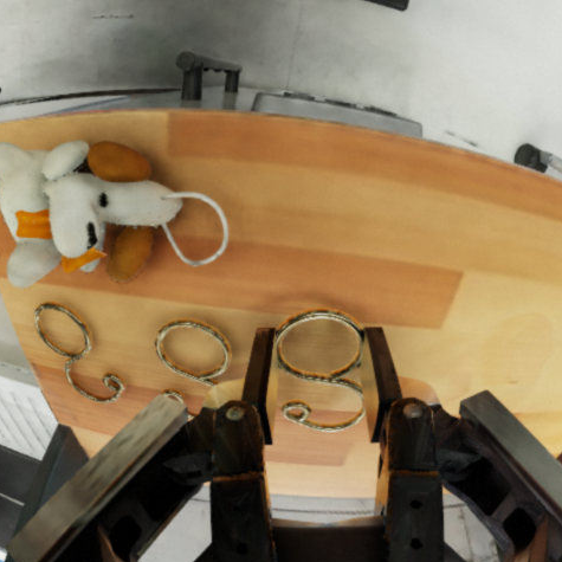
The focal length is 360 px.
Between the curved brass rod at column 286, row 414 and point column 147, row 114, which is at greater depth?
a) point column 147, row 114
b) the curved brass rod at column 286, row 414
b)
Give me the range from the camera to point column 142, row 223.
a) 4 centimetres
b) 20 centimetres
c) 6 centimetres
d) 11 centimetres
d)
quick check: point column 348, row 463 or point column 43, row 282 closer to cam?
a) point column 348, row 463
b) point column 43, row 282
b)
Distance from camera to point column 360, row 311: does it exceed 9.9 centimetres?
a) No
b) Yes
b)
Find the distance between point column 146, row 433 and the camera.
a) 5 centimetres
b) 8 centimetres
b)
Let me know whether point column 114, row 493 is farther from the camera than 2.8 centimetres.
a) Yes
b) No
a)
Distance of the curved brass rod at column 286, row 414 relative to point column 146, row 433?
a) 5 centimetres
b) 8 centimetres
b)
